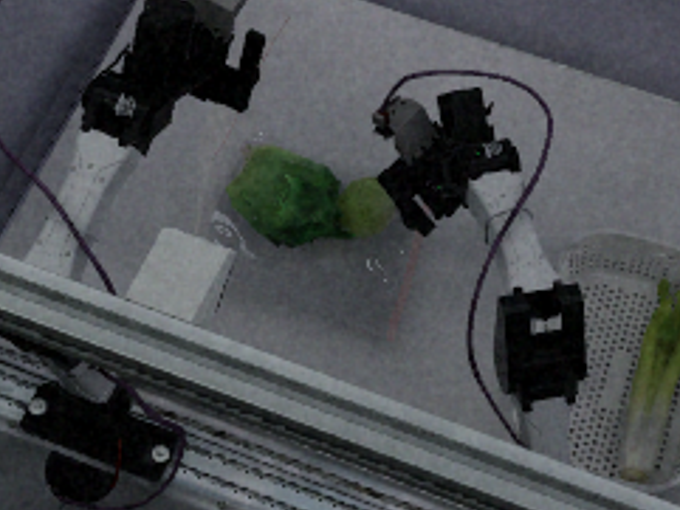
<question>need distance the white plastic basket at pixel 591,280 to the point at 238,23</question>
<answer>Looks like 2.2 ft.</answer>
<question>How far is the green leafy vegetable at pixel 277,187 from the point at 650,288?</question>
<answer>1.7 ft</answer>
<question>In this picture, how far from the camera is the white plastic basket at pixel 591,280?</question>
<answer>Roughly 7.4 ft from the viewpoint.</answer>
